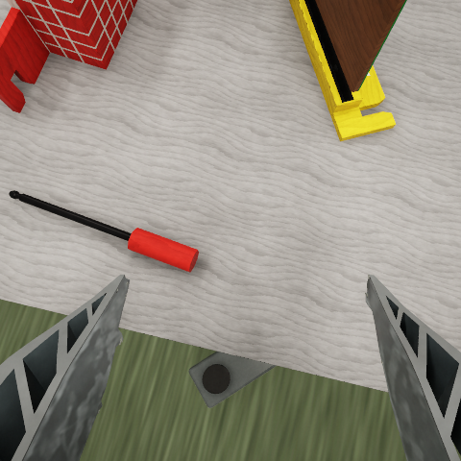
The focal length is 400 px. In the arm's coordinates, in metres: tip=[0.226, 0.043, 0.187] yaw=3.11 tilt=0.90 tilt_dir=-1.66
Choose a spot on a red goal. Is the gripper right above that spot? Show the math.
Red goal: pixel (23, 39)
Where the gripper would land: (241, 303)
Error right in the picture ≈ -0.136 m
Error up in the picture ≈ 0.159 m
Picture right, in the arm's axes = (cos(yaw), sin(yaw)) = (cos(3.11), sin(3.11)) = (-1.000, 0.032)
Picture up, in the arm's axes = (-sin(yaw), cos(yaw)) = (-0.032, -1.000)
Move = error right × picture right + error up × picture up = -0.136 × (-1.000, 0.032) + 0.159 × (-0.032, -1.000) = (0.131, -0.163) m
Goal = tip + move = (0.226, 0.043) + (0.131, -0.163) = (0.357, -0.120) m
Length of the move = √(0.131² + (-0.163)²) = 0.209 m
Lined up (within 0.02 m)? 0.209 ≥ 0.02, so no
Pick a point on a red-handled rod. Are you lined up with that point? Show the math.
Red-handled rod: pixel (163, 248)
Where the gripper would land: (241, 303)
Error right in the picture ≈ -0.046 m
Error up in the picture ≈ 0.033 m
Picture right, in the arm's axes = (cos(yaw), sin(yaw)) = (cos(3.11), sin(3.11)) = (-1.000, 0.032)
Picture up, in the arm's axes = (-sin(yaw), cos(yaw)) = (-0.032, -1.000)
Move = error right × picture right + error up × picture up = -0.046 × (-1.000, 0.032) + 0.033 × (-0.032, -1.000) = (0.045, -0.034) m
Goal = tip + move = (0.226, 0.043) + (0.045, -0.034) = (0.271, 0.009) m
Length of the move = √(0.045² + (-0.034)²) = 0.056 m
Lined up (within 0.02 m)? 0.056 ≥ 0.02, so no
